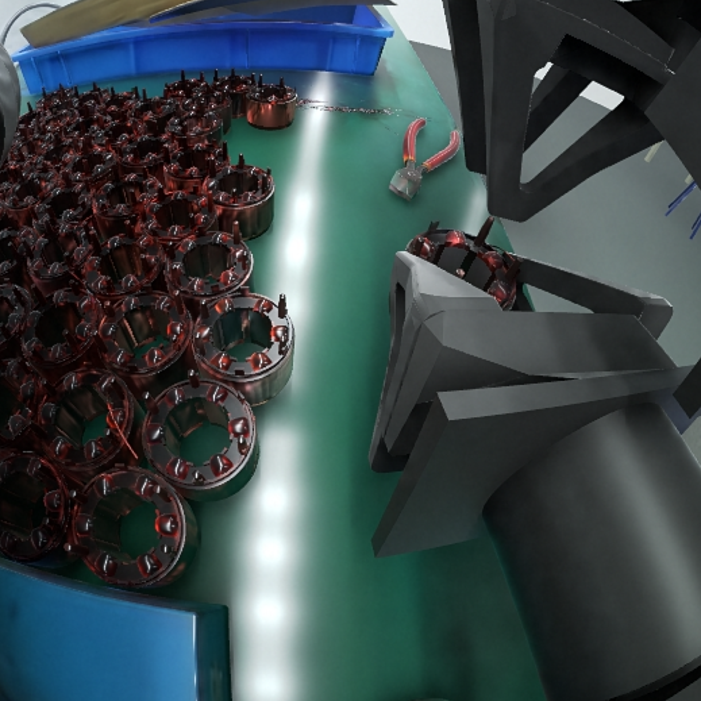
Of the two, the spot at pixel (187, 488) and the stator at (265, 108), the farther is the stator at (265, 108).
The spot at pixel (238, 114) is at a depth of 13.7 inches.
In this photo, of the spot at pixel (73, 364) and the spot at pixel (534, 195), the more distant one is the spot at pixel (73, 364).
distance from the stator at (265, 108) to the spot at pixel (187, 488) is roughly 13.0 inches
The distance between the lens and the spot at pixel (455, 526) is 3.8 inches.
